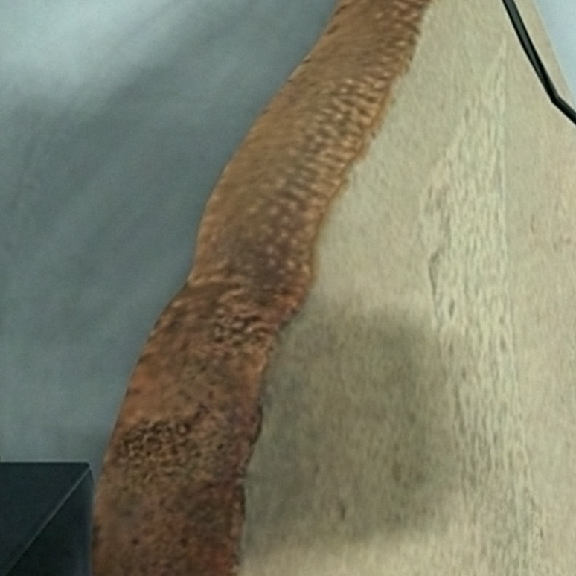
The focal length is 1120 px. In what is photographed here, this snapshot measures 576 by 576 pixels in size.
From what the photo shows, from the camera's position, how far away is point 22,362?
155mm

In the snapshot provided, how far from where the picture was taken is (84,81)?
0.515ft

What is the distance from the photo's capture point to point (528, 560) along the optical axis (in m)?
0.16

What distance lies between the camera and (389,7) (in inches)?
6.17

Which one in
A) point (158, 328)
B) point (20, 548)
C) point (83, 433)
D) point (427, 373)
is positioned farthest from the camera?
point (83, 433)

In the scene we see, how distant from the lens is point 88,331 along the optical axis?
0.529ft

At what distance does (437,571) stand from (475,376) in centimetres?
2.9

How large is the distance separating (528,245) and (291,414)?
0.07 m

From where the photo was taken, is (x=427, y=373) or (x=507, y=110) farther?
(x=507, y=110)

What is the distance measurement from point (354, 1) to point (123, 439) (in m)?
0.08

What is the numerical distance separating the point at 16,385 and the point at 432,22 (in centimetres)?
7.6

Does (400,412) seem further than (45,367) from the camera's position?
No

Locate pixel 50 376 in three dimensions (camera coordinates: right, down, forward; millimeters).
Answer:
(-33, 12, 158)

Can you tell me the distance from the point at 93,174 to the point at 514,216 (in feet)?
0.21

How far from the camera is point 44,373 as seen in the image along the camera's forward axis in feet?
0.52

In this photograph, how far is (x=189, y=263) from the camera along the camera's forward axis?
17.3 centimetres

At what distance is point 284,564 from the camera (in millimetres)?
112

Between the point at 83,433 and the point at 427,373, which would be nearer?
the point at 427,373

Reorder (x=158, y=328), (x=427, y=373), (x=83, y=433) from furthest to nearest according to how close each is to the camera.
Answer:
(x=83, y=433) → (x=427, y=373) → (x=158, y=328)

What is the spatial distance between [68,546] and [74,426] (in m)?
0.06

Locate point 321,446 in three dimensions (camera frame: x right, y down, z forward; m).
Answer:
(0.004, 0.017, 0.120)

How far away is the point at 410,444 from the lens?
0.447 ft

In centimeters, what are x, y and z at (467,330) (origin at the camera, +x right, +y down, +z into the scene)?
(2.5, 0.6, 15.4)
